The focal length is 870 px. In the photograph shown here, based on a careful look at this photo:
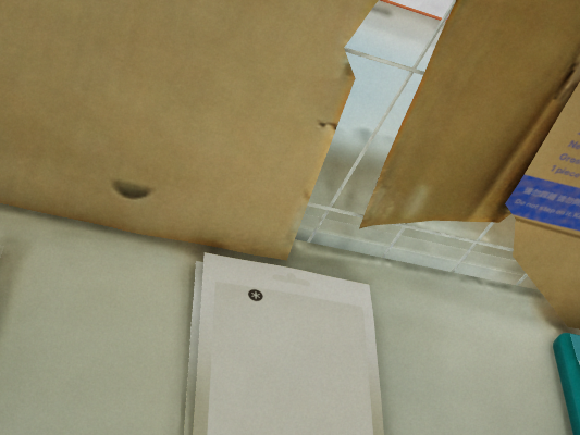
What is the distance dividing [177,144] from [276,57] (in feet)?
0.28

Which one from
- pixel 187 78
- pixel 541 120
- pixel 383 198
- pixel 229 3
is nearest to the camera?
pixel 229 3

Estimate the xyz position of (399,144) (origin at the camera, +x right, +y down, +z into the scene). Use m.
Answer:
(0.069, -0.046, 0.548)

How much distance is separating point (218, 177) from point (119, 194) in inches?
2.48

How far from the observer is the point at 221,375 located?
0.52 meters

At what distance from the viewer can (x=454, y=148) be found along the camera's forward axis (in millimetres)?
562

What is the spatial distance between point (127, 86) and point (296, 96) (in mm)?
95

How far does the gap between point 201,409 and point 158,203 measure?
0.14m

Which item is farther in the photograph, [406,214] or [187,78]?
[406,214]

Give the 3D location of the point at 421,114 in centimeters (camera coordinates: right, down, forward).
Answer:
(8.1, -6.3, 53.3)

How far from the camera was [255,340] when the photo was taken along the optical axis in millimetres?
547

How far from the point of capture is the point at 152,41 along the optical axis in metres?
0.48

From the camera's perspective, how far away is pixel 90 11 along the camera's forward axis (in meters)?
0.47

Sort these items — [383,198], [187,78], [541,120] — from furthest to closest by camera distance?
[383,198]
[541,120]
[187,78]

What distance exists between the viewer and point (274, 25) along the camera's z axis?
1.564 feet

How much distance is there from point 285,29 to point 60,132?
14.9 cm

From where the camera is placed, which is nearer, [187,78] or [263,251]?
[187,78]

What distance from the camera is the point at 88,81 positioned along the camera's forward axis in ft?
1.65

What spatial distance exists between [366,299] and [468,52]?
0.19 m

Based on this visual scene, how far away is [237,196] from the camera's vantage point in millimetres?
567

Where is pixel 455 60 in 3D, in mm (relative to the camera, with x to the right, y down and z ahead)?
(96, -91, 501)

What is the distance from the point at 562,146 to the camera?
1.783 feet

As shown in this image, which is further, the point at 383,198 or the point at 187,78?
the point at 383,198
